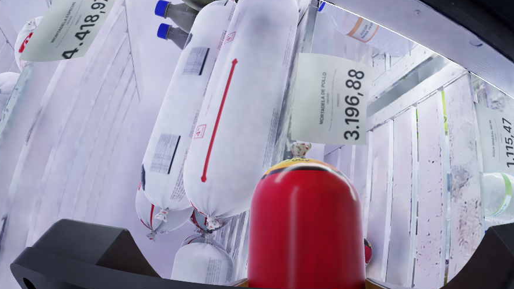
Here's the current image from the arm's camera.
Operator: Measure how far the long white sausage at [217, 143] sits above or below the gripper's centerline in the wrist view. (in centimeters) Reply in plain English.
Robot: In the gripper frame, the vertical correction needed to align with the long white sausage at [217, 143] is 2.8 cm up.
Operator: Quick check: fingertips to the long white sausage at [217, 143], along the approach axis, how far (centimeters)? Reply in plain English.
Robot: In the pointing direction, the distance still to close between the jaws and the long white sausage at [217, 143] is 11.5 cm.
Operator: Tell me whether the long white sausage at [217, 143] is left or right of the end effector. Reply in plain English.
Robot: Measured against the claw, the long white sausage at [217, 143] lies left.
